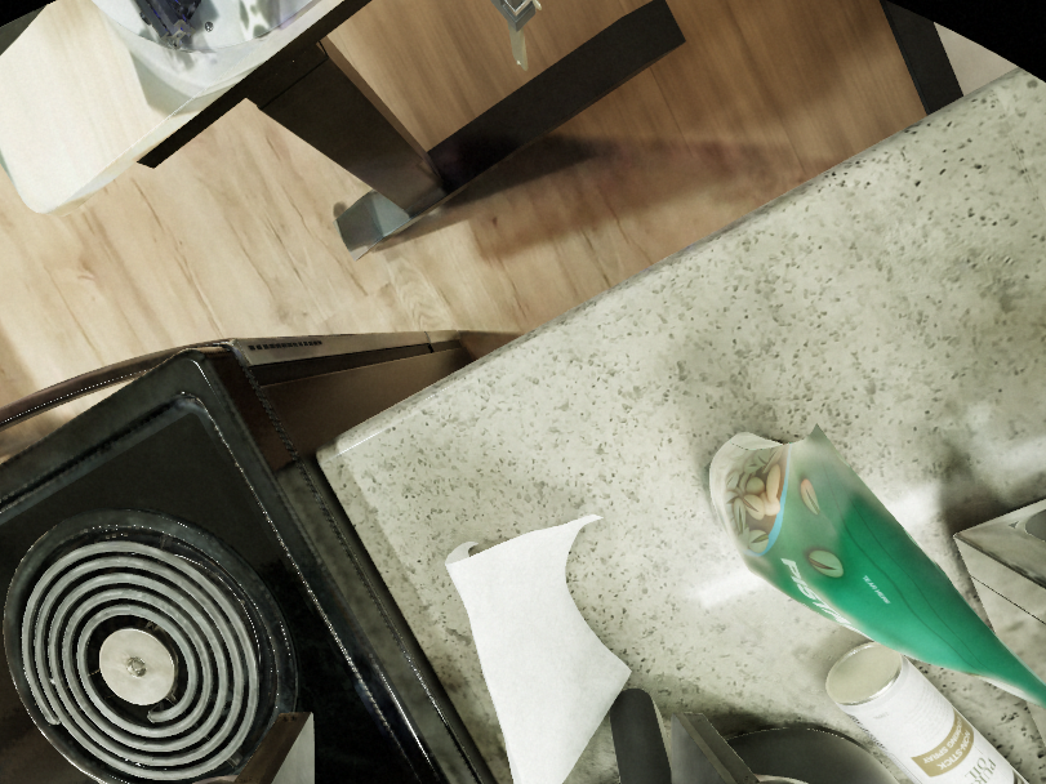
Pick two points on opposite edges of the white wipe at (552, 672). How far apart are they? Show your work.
Physical size ~ 14.4 cm
Edge pixels: (522, 535), (573, 767)
Size in the image = sqrt((573 - 522)**2 + (767 - 535)**2) = 238 px
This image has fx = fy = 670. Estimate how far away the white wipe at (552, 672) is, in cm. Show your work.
Distance from the camera = focal length * physical size / size in the image = 670 * 14.4 / 238 = 40.5 cm
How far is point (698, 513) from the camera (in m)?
0.455
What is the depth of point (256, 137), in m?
1.310
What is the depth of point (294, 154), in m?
1.304
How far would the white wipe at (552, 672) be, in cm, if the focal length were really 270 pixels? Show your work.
Distance from the camera = focal length * physical size / size in the image = 270 * 14.4 / 238 = 16.3 cm
